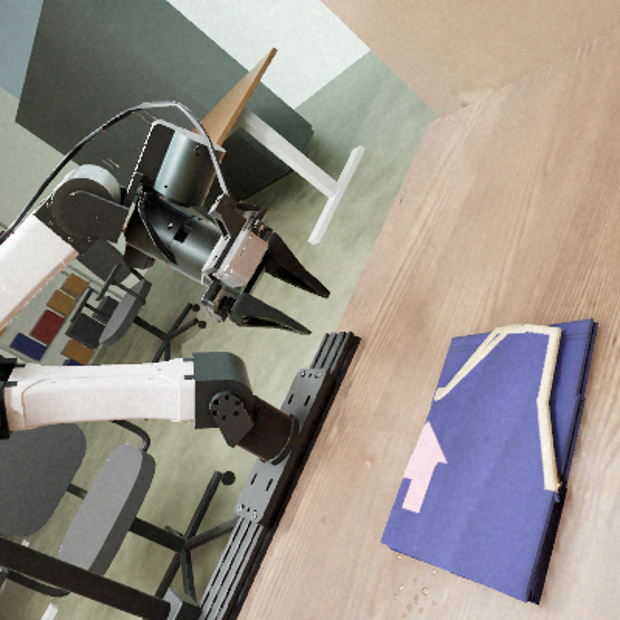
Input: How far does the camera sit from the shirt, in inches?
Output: 16.8
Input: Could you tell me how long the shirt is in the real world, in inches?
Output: 8.5
